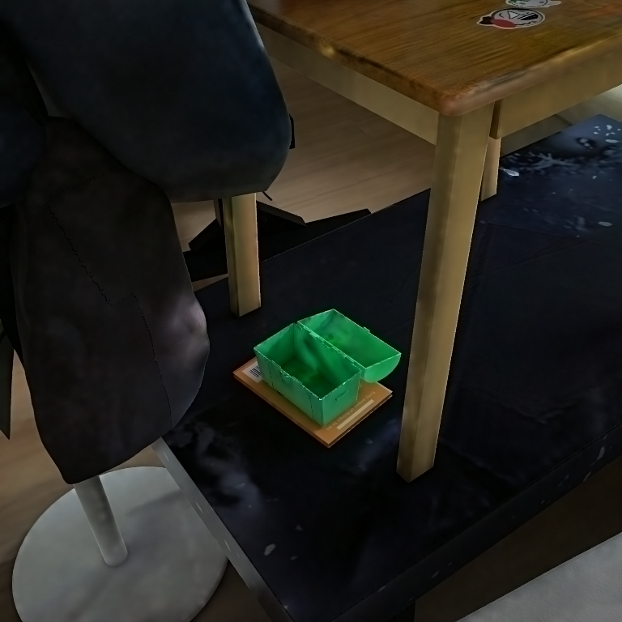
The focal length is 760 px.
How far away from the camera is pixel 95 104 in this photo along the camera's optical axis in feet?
2.32

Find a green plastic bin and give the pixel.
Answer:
(289, 364)

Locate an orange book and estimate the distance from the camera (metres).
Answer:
(246, 373), 1.104 metres

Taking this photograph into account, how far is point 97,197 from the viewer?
772mm

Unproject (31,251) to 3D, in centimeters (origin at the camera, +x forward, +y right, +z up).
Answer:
(74.3, -27.3, 5.8)

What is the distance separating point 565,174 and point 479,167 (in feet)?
2.89

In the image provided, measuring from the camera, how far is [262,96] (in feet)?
2.29

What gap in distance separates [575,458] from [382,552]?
293 mm

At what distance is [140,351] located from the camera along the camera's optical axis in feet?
2.81

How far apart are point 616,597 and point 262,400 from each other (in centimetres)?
50.6

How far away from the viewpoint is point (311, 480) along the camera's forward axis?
967 millimetres

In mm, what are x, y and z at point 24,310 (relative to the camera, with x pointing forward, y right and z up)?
(764, -287, 0)

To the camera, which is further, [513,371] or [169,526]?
[169,526]

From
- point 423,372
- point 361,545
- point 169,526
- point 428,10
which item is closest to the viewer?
point 428,10

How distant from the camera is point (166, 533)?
4.479 feet

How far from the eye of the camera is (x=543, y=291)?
123.1 centimetres

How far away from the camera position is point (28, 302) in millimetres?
751

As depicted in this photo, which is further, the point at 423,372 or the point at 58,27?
the point at 423,372

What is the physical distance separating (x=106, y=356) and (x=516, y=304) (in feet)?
2.21
